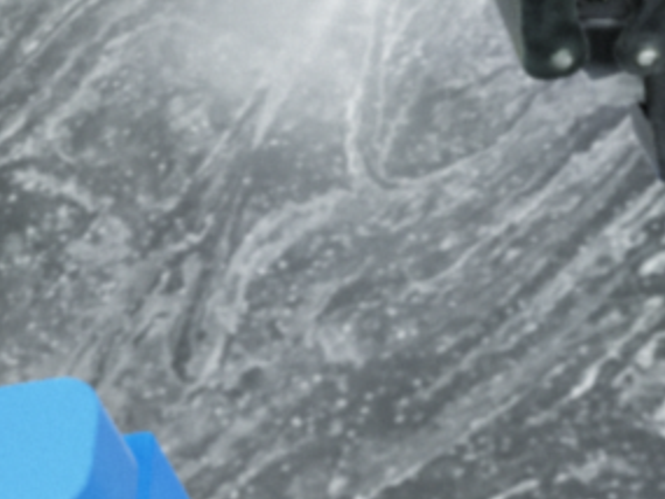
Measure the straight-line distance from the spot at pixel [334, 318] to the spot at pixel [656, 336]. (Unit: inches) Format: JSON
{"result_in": 3.5}
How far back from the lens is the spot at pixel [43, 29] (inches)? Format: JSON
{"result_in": 21.8}
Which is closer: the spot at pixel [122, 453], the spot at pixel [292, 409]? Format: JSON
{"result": "spot at pixel [122, 453]"}
